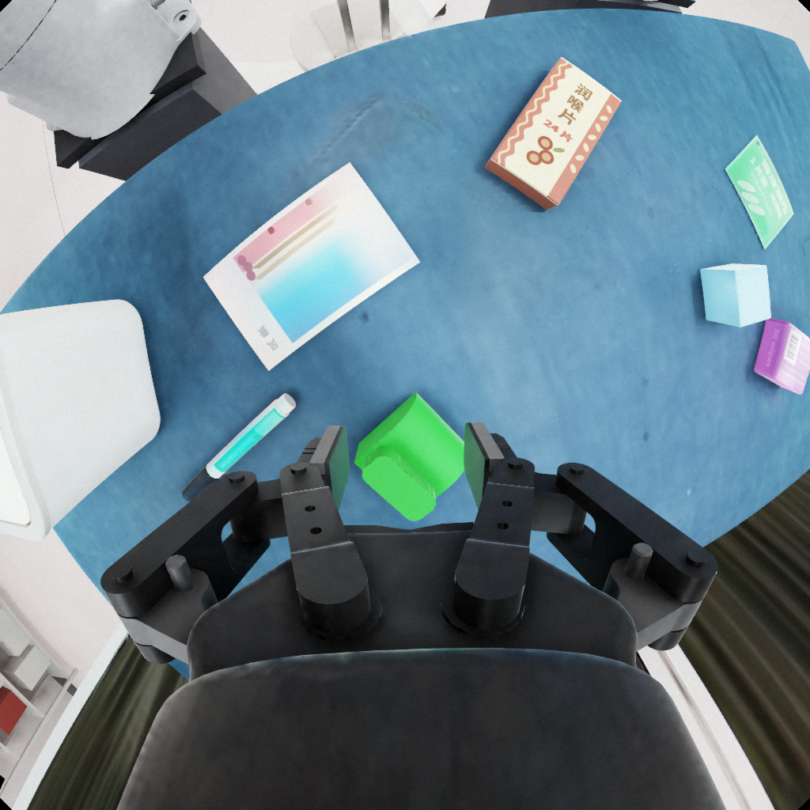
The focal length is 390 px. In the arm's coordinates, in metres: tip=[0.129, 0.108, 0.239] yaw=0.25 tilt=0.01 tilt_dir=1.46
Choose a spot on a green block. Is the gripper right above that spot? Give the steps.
Green block: pixel (402, 471)
Going straight down, the gripper lands at: (403, 370)
Offset right in the image: about -0.002 m
Offset up in the image: about -0.057 m
Image right, in the arm's axes = (cos(yaw), sin(yaw)) = (cos(0.25), sin(0.25)) = (0.969, 0.247)
Image up, in the arm's axes = (-sin(yaw), cos(yaw)) = (-0.247, 0.969)
Move = offset right * image right + offset up * image up = -0.002 * (0.969, 0.247) + (-0.057) * (-0.247, 0.969) = (0.012, -0.056) m
Target = tip + move = (0.129, 0.108) + (0.012, -0.056) = (0.141, 0.052) m
Length of the move = sqrt(0.012^2 + (-0.056)^2) = 0.057 m
Lined up (within 0.02 m)? 0.057 >= 0.02, so no
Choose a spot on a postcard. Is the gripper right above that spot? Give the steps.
Postcard: pixel (340, 228)
Going straight down, the gripper lands at: (403, 370)
Offset right in the image: about -0.042 m
Offset up in the image: about 0.109 m
Image right, in the arm's axes = (cos(yaw), sin(yaw)) = (cos(0.25), sin(0.25)) = (0.969, 0.247)
Image up, in the arm's axes = (-sin(yaw), cos(yaw)) = (-0.247, 0.969)
Move = offset right * image right + offset up * image up = -0.042 * (0.969, 0.247) + 0.109 * (-0.247, 0.969) = (-0.068, 0.095) m
Target = tip + move = (0.129, 0.108) + (-0.068, 0.095) = (0.061, 0.203) m
Length of the move = sqrt((-0.068)^2 + 0.095^2) = 0.117 m
Lined up (within 0.02 m)? 0.117 >= 0.02, so no
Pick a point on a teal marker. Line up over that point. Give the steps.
Teal marker: pixel (263, 426)
Going straight down, the gripper lands at: (403, 370)
Offset right in the image: about -0.110 m
Offset up in the image: about -0.037 m
Image right, in the arm's axes = (cos(yaw), sin(yaw)) = (cos(0.25), sin(0.25)) = (0.969, 0.247)
Image up, in the arm's axes = (-sin(yaw), cos(yaw)) = (-0.247, 0.969)
Move = offset right * image right + offset up * image up = -0.110 * (0.969, 0.247) + (-0.037) * (-0.247, 0.969) = (-0.097, -0.063) m
Target = tip + move = (0.129, 0.108) + (-0.097, -0.063) = (0.032, 0.045) m
Length of the move = sqrt((-0.097)^2 + (-0.063)^2) = 0.116 m
Lined up to begin with (within 0.02 m)? 0.116 >= 0.02, so no
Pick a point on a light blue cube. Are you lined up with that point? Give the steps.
Light blue cube: pixel (724, 293)
Going straight down, the gripper lands at: (403, 370)
Offset right in the image: about 0.277 m
Offset up in the image: about 0.075 m
Image right, in the arm's axes = (cos(yaw), sin(yaw)) = (cos(0.25), sin(0.25)) = (0.969, 0.247)
Image up, in the arm's axes = (-sin(yaw), cos(yaw)) = (-0.247, 0.969)
Move = offset right * image right + offset up * image up = 0.277 * (0.969, 0.247) + 0.075 * (-0.247, 0.969) = (0.250, 0.141) m
Target = tip + move = (0.129, 0.108) + (0.250, 0.141) = (0.379, 0.249) m
Length of the move = sqrt(0.250^2 + 0.141^2) = 0.287 m
Lined up (within 0.02 m)? 0.287 >= 0.02, so no
